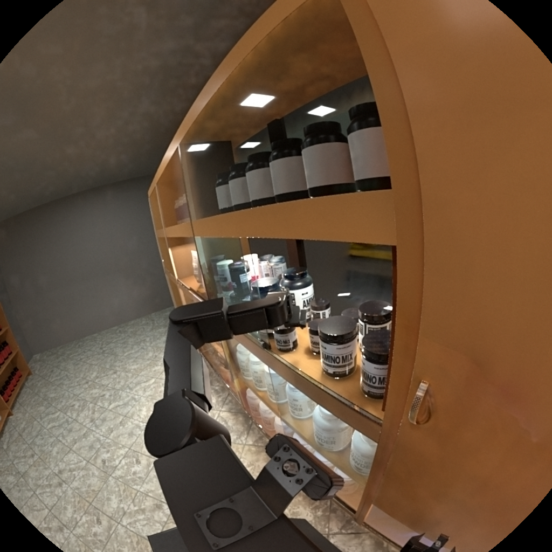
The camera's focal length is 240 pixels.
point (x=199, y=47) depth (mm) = 992
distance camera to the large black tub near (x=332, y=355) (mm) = 694
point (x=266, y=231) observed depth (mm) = 695
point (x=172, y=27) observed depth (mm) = 723
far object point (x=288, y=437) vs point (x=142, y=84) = point (x=142, y=84)
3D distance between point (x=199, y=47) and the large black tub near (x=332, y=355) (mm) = 1867
